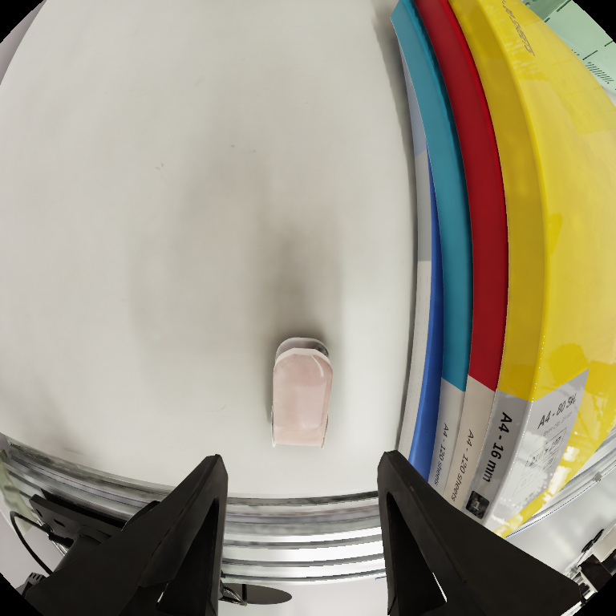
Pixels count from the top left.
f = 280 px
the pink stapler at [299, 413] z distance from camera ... 11.4 centimetres
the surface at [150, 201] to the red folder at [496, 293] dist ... 16.9 centimetres
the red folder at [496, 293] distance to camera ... 8.5 centimetres
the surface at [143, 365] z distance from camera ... 14.1 centimetres
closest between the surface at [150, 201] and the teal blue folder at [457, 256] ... the teal blue folder at [457, 256]
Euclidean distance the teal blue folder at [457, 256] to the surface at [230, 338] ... 11.6 centimetres
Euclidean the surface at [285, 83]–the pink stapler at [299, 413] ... 17.2 centimetres
